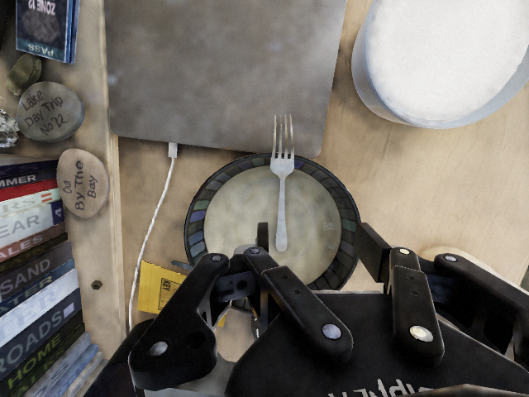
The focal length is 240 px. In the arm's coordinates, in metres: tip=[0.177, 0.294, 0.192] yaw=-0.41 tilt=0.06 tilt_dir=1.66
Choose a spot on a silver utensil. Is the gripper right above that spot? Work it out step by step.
Silver utensil: at (281, 235)
Going straight down, the gripper lands at: (294, 190)
Gap right in the image: about -0.015 m
Gap up in the image: about -0.059 m
Image right, in the arm's axes = (cos(yaw), sin(yaw)) = (cos(-0.41), sin(-0.41)) = (0.917, -0.399)
Image up, in the arm's axes = (-sin(yaw), cos(yaw)) = (0.399, 0.917)
Move = gap right * image right + gap up * image up = -0.015 * (0.917, -0.399) + (-0.059) * (0.399, 0.917) = (-0.037, -0.048) m
New position = tip + move = (0.177, 0.294) + (-0.037, -0.048) = (0.140, 0.246) m
Length of the move = sqrt((-0.037)^2 + (-0.048)^2) = 0.061 m
Lined up (within 0.02 m)? 0.061 >= 0.02, so no
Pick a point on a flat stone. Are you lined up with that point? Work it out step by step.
Flat stone: at (84, 174)
Going straight down, the gripper lands at: (294, 190)
Gap right in the image: about -0.256 m
Gap up in the image: about 0.021 m
Image right, in the arm's axes = (cos(yaw), sin(yaw)) = (cos(-0.41), sin(-0.41)) = (0.917, -0.399)
Image up, in the arm's axes = (-sin(yaw), cos(yaw)) = (0.399, 0.917)
Move = gap right * image right + gap up * image up = -0.256 * (0.917, -0.399) + 0.021 * (0.399, 0.917) = (-0.226, 0.121) m
New position = tip + move = (0.177, 0.294) + (-0.226, 0.121) = (-0.049, 0.415) m
Length of the move = sqrt((-0.226)^2 + 0.121^2) = 0.256 m
Lined up (within 0.02 m)? 0.256 >= 0.02, so no
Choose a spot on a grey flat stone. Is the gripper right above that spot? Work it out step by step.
Grey flat stone: at (42, 99)
Going straight down, the gripper lands at: (294, 190)
Gap right in the image: about -0.283 m
Gap up in the image: about 0.105 m
Image right, in the arm's axes = (cos(yaw), sin(yaw)) = (cos(-0.41), sin(-0.41)) = (0.917, -0.399)
Image up, in the arm's axes = (-sin(yaw), cos(yaw)) = (0.399, 0.917)
Move = gap right * image right + gap up * image up = -0.283 * (0.917, -0.399) + 0.105 * (0.399, 0.917) = (-0.218, 0.209) m
New position = tip + move = (0.177, 0.294) + (-0.218, 0.209) = (-0.041, 0.503) m
Length of the move = sqrt((-0.218)^2 + 0.209^2) = 0.302 m
Lined up (within 0.02 m)? 0.302 >= 0.02, so no
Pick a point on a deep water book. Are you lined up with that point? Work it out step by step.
Deep water book: at (69, 265)
Going straight down, the gripper lands at: (294, 190)
Gap right in the image: about -0.304 m
Gap up in the image: about -0.106 m
Image right, in the arm's axes = (cos(yaw), sin(yaw)) = (cos(-0.41), sin(-0.41)) = (0.917, -0.399)
Image up, in the arm's axes = (-sin(yaw), cos(yaw)) = (0.399, 0.917)
Move = gap right * image right + gap up * image up = -0.304 * (0.917, -0.399) + (-0.106) * (0.399, 0.917) = (-0.321, 0.024) m
New position = tip + move = (0.177, 0.294) + (-0.321, 0.024) = (-0.144, 0.318) m
Length of the move = sqrt((-0.321)^2 + 0.024^2) = 0.322 m
Lined up (within 0.02 m)? 0.322 >= 0.02, so no
